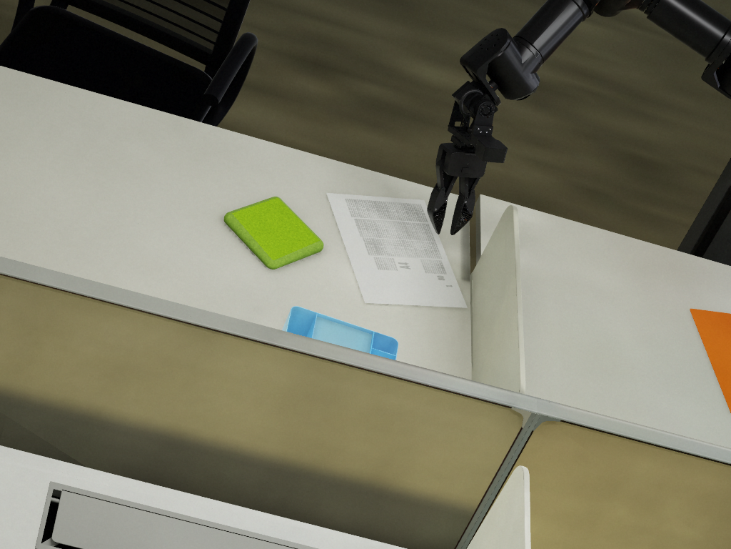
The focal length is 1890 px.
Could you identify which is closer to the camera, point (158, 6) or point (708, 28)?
point (708, 28)

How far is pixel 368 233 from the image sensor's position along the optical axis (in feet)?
11.807

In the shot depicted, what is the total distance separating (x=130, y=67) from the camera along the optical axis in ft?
13.982

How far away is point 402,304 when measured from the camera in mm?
3481

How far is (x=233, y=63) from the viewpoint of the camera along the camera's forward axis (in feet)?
13.374

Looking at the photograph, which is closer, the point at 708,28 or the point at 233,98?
the point at 708,28

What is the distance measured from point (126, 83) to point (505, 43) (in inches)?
43.26

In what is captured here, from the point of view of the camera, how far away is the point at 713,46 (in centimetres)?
354.2

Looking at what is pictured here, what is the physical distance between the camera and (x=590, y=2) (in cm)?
352.3

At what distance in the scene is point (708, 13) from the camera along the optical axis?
11.622 feet

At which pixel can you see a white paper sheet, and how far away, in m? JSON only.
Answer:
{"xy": [381, 261], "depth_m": 3.550}

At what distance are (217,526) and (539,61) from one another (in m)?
1.070

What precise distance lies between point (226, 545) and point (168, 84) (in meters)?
1.500

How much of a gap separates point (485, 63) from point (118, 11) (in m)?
1.249

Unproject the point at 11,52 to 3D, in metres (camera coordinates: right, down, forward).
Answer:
(-0.782, -0.489, 4.164)

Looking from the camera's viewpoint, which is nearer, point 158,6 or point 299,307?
point 299,307

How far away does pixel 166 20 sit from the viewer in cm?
435.2

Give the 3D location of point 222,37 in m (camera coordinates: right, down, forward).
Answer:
(-0.328, -0.542, 4.323)
